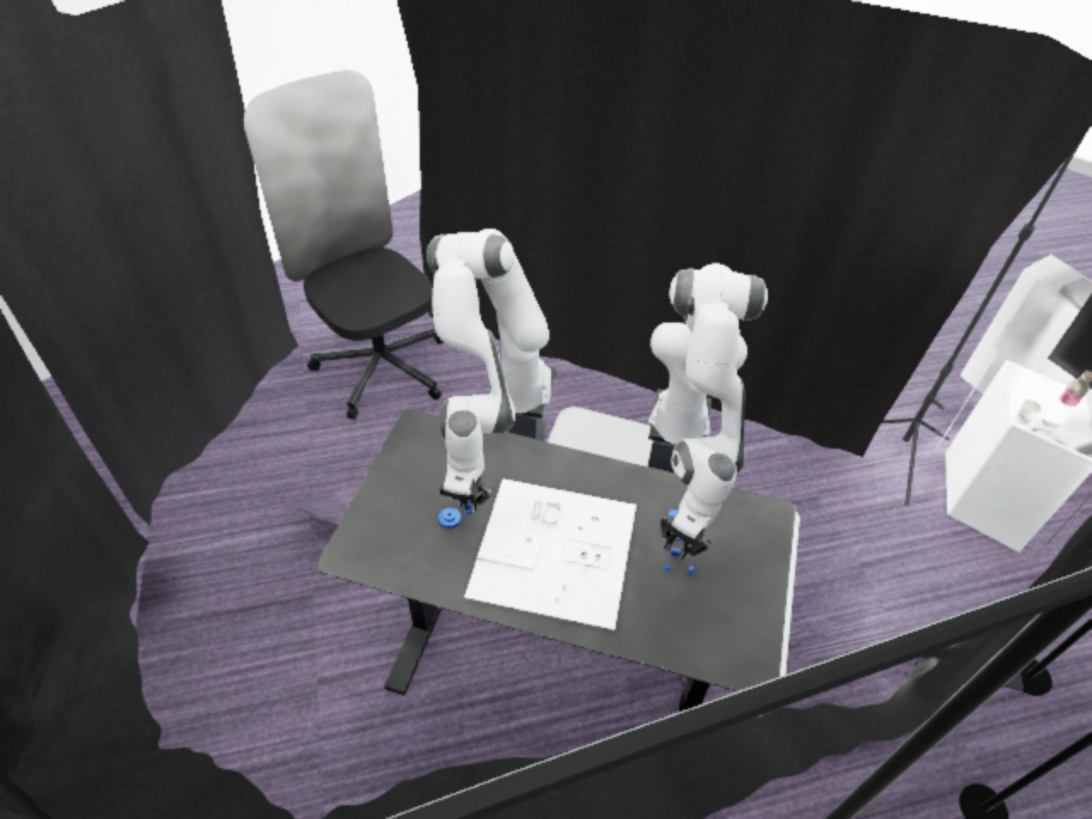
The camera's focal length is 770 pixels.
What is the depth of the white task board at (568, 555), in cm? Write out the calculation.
Real size ≈ 38.4 cm
Edges: (482, 539), (626, 567)
Size in the image = √((626 − 482)² + (567 − 539)²) = 147 px
Depth = focal length × real size ÷ size in the image = 770 × 38.4 ÷ 147 = 201.1 cm
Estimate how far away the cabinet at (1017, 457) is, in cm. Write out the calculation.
Real size ≈ 50.7 cm
Edges: (965, 423), (1072, 493)
Size in the image = √((1072 − 965)² + (493 − 423)²) = 128 px
Depth = focal length × real size ÷ size in the image = 770 × 50.7 ÷ 128 = 305.0 cm
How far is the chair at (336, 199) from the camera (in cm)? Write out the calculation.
Real size ≈ 118.2 cm
Edges: (304, 78), (379, 361)
Size in the image = √((379 − 304)² + (361 − 78)²) = 293 px
Depth = focal length × real size ÷ size in the image = 770 × 118.2 ÷ 293 = 310.6 cm
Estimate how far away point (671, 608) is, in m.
1.947
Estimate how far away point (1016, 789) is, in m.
2.178
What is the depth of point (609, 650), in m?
1.866
